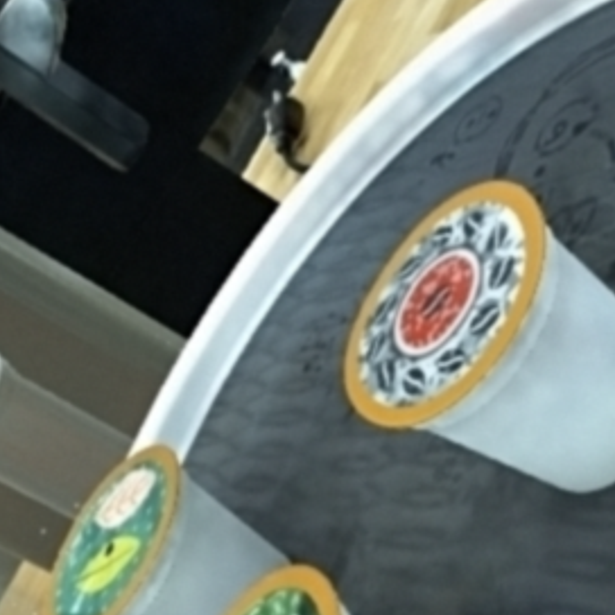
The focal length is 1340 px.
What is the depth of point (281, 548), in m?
0.329
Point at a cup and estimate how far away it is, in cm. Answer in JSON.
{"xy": [543, 335], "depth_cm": 22.5}
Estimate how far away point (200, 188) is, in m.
0.538
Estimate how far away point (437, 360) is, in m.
0.232
